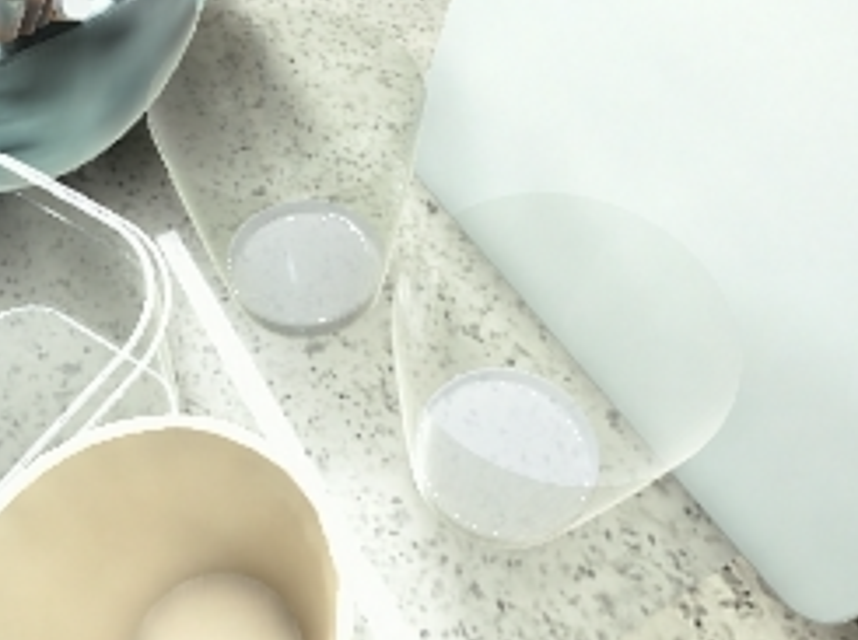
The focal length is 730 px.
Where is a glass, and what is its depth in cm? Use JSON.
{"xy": [593, 344], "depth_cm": 25.3}
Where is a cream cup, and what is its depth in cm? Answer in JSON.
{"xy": [155, 610], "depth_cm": 24.3}
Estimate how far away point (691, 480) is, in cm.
26.1
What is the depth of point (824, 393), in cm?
21.0
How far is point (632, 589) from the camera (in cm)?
25.0
